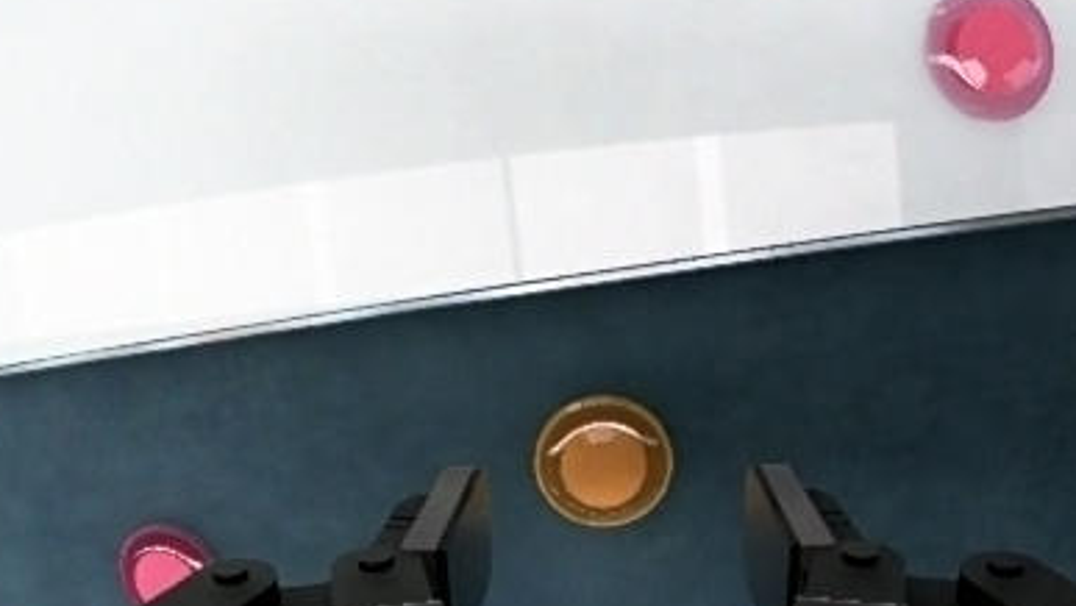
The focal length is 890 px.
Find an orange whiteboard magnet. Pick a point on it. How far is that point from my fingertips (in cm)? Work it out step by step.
Where the fingertips would meet: at (617, 529), depth ≈ 15.0 cm
Orange whiteboard magnet: at (629, 451), depth ≈ 19.0 cm
Forward = object depth − fingertip depth = 19.0 − 15.0 = 4.0 cm
Right of the fingertips ≈ 0.3 cm
Down from the fingertips ≈ -0.7 cm
Distance = √(forward² + right² + down²) = √(4.0² + 0.3² + (-0.7)²) = 4.1 cm
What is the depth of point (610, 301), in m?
0.191
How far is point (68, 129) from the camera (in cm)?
17.5
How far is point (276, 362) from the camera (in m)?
0.194
